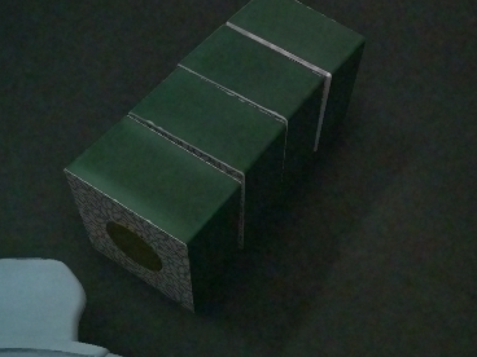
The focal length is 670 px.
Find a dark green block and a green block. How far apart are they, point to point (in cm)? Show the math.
Dark green block: at (290, 40), depth ≈ 19.9 cm
Green block: at (244, 57), depth ≈ 19.3 cm
Offset across the image ≈ 1.4 cm
Depth offset = 19.9 - 19.3 = 0.6 cm
Straight-line distance = √(offset across the image² + depth offset²) = √(1.4² + 0.6²) = 1.5 cm
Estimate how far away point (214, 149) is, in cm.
17.2
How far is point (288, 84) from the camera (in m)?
0.189
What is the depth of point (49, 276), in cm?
12.9
